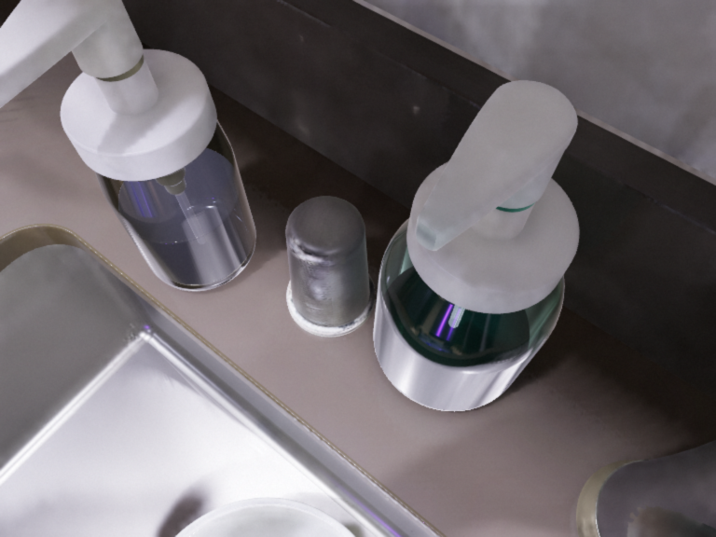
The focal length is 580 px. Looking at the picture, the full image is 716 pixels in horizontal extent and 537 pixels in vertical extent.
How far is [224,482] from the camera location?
450mm

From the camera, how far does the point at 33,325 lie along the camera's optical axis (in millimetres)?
403

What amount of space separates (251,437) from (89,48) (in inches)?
13.25

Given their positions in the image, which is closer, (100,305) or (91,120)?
(91,120)

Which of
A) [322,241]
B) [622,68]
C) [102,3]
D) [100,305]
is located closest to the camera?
[102,3]

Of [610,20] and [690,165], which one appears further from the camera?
[690,165]

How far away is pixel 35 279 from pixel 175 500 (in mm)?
195

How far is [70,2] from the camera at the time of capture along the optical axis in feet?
0.590

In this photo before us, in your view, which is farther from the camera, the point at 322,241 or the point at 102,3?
the point at 322,241

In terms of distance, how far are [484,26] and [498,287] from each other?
118 millimetres

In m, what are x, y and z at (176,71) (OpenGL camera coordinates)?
(-0.074, 0.081, -0.237)

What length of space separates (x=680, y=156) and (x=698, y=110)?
0.022 m

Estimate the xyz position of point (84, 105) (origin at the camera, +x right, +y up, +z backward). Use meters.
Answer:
(-0.108, 0.064, -0.229)

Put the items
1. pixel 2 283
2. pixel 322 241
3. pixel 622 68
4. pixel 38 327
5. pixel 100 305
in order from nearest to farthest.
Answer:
pixel 622 68 → pixel 322 241 → pixel 2 283 → pixel 38 327 → pixel 100 305

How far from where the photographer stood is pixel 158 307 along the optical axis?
32.0 centimetres

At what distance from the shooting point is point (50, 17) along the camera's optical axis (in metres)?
0.177

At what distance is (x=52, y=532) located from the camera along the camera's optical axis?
43.2 cm

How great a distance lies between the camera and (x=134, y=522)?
1.433ft

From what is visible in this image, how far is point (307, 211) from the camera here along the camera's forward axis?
0.259 meters

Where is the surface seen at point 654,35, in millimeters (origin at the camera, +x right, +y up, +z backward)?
(101, 79, -197)

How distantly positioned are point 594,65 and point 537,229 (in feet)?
0.240

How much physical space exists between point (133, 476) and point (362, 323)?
0.264 meters

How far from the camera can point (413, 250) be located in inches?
8.02
